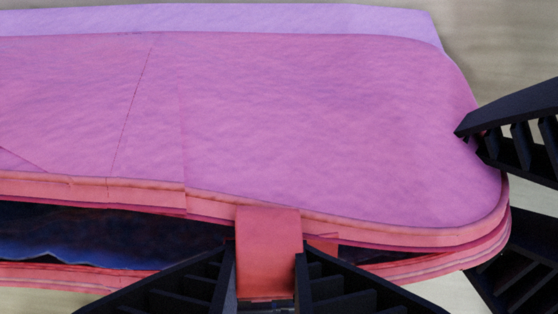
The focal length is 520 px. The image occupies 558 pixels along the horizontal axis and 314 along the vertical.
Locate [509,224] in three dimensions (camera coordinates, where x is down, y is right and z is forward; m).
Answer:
(0.019, 0.063, 0.142)

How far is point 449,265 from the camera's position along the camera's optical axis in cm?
12.5

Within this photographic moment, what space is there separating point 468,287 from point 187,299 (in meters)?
0.202

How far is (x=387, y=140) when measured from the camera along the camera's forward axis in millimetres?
139

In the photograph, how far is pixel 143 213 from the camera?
176mm

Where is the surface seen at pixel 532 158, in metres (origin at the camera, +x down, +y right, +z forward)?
(0.001, 0.070, 0.144)

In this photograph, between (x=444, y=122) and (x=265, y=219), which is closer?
(x=265, y=219)

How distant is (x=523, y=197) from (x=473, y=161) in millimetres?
105

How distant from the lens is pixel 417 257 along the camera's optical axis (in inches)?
4.87

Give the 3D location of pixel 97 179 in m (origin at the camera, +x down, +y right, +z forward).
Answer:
(0.005, -0.039, 0.112)

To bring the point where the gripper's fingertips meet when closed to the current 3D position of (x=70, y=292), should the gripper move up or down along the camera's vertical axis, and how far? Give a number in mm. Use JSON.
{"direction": "down", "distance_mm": 35}

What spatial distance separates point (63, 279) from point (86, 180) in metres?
0.029

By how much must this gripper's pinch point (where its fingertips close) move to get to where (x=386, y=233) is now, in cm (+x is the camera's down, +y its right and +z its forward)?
(-1.4, 2.8, 0.2)

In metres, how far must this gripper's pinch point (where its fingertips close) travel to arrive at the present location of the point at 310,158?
0.035

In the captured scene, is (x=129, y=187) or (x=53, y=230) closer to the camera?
(x=129, y=187)

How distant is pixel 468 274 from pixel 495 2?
0.104m

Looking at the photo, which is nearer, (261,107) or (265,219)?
(265,219)

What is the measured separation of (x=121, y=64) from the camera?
157mm

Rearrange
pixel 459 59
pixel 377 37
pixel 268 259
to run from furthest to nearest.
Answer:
pixel 459 59 → pixel 377 37 → pixel 268 259

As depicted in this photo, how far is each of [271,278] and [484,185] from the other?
2.65 inches

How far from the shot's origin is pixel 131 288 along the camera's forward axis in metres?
0.090

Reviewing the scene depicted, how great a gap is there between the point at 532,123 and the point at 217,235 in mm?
142

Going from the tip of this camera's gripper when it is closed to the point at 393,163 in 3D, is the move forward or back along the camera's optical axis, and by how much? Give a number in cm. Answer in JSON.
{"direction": "forward", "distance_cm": 1.8}

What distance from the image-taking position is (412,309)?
0.281ft

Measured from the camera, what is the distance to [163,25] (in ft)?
0.615

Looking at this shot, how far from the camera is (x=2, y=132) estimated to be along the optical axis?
0.425ft

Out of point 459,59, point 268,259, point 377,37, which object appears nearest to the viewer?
point 268,259
